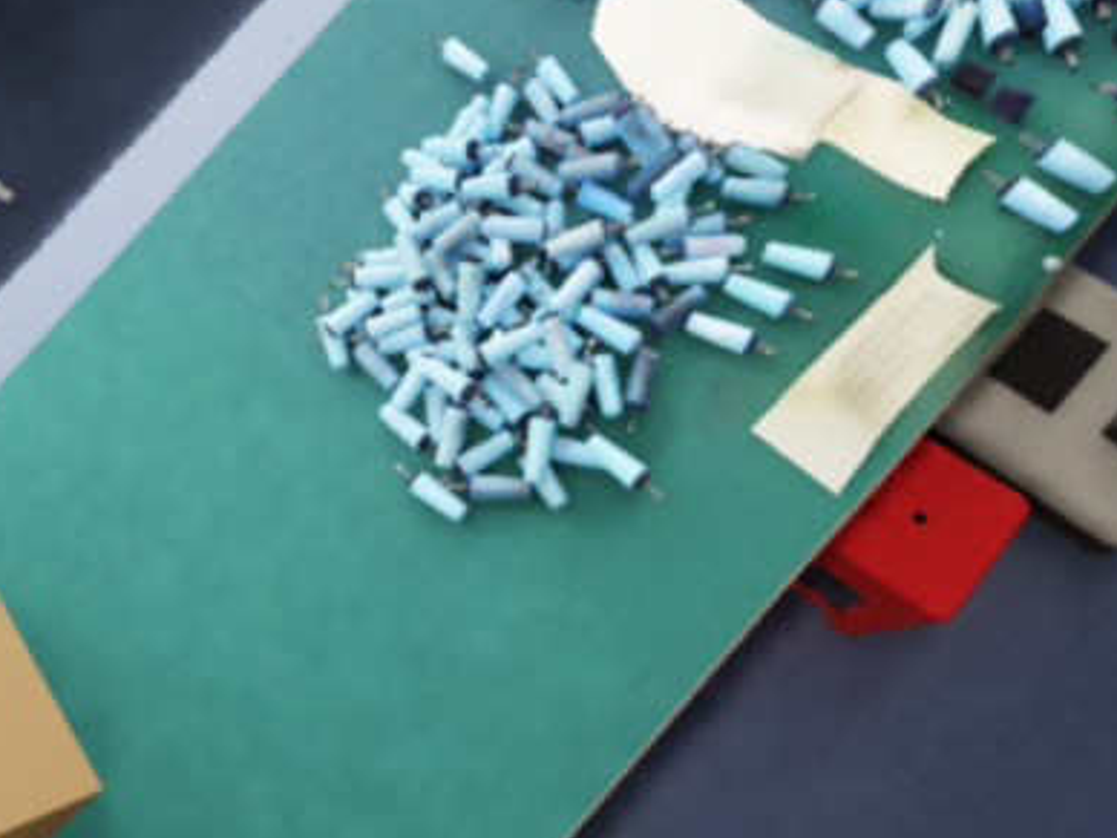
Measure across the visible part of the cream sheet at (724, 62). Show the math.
Physical span ≈ 22.8 cm
Edges: (686, 129), (754, 11)
Span in pixels = √((754 - 686)² + (129 - 11)²) = 136 px
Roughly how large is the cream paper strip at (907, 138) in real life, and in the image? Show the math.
Physical span ≈ 18.7 cm
Edges: (847, 104), (961, 169)
Span in pixels = √((961 - 847)² + (169 - 104)²) = 131 px
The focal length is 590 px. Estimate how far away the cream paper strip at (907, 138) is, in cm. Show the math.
Depth = focal length · physical span / span in pixels = 590 · 18.7 / 131 = 84.2 cm
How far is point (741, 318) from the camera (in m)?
0.855
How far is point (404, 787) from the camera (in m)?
0.817
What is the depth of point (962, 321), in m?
0.793
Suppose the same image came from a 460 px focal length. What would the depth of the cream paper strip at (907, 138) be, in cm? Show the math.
Depth = focal length · physical span / span in pixels = 460 · 18.7 / 131 = 65.7 cm
